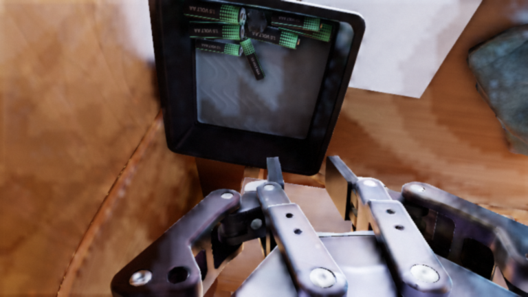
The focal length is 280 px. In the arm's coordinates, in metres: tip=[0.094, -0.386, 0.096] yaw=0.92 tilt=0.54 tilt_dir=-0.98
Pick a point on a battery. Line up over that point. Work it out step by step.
Battery: at (258, 68)
Going straight down, the gripper lands at: (310, 45)
Offset right in the picture ≈ -0.051 m
Offset up in the picture ≈ -0.021 m
Picture right, in the arm's axes = (cos(yaw), sin(yaw)) = (cos(0.92), sin(0.92)) = (0.606, 0.796)
Picture up, in the arm's axes = (-sin(yaw), cos(yaw)) = (-0.796, 0.606)
Move = offset right * picture right + offset up * picture up = -0.051 * (0.606, 0.796) + (-0.021) * (-0.796, 0.606) = (-0.014, -0.053) m
Target = tip + move = (0.094, -0.386) + (-0.014, -0.053) = (0.080, -0.439) m
Distance to move = sqrt((-0.014)^2 + (-0.053)^2) = 0.055 m
Lined up already (within 0.02 m)? 0.055 >= 0.02, so no
